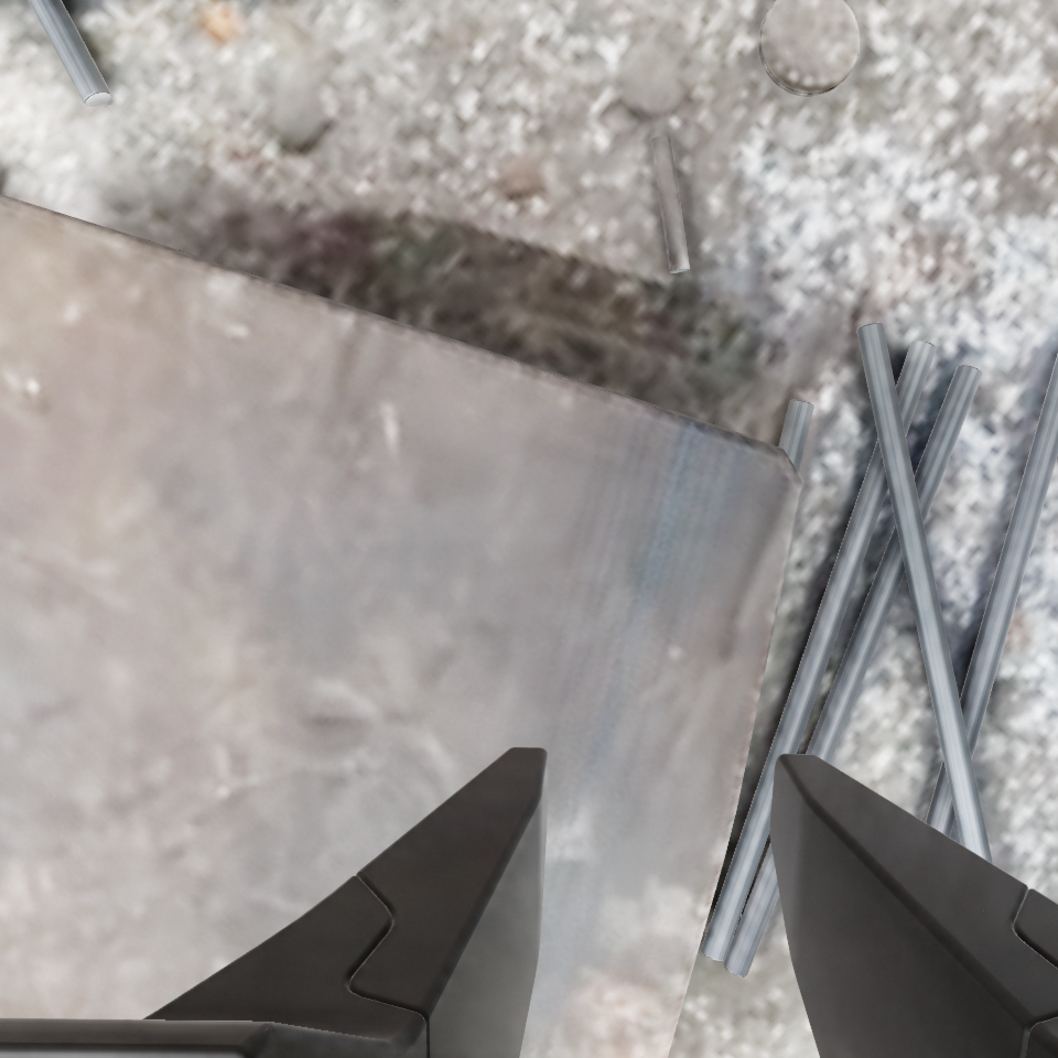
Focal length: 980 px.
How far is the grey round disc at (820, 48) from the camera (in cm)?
23.3
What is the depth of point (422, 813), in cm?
16.5
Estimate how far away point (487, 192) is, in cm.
22.9
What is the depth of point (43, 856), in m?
0.17
